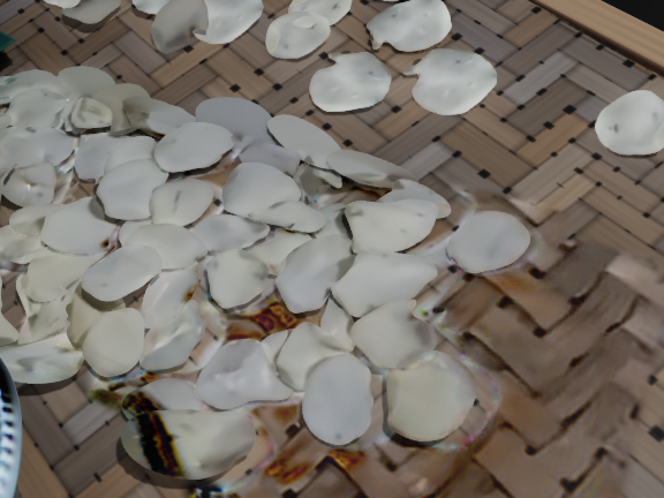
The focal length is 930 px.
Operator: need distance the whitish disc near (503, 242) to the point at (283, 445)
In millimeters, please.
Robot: ~162 millimeters
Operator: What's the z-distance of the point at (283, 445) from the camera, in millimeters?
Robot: Roughly 466 millimeters from the viewpoint.
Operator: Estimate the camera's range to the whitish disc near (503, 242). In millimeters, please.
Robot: Close to 509 millimeters.
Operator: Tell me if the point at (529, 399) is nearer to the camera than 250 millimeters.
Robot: Nope.
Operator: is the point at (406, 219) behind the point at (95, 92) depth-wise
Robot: Nope.
